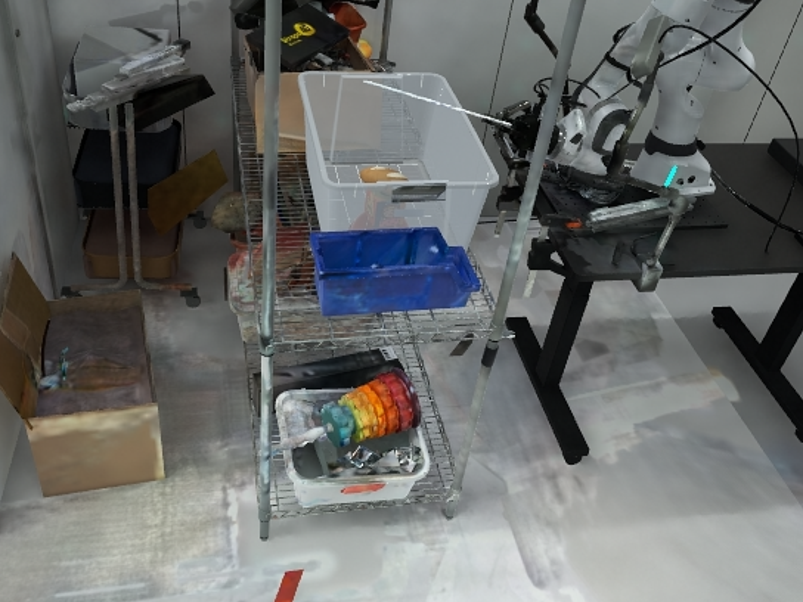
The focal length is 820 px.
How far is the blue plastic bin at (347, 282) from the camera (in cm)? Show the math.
Real size ≈ 18.1 cm
Opposite edges: (393, 228), (398, 310)
Size in pixels = √((398 - 393)² + (310 - 228)²) = 82 px
Depth = focal length × real size / size in pixels = 820 × 18.1 / 82 = 181.0 cm
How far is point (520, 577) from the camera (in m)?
2.112
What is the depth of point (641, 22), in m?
1.704
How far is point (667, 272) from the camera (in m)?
1.958
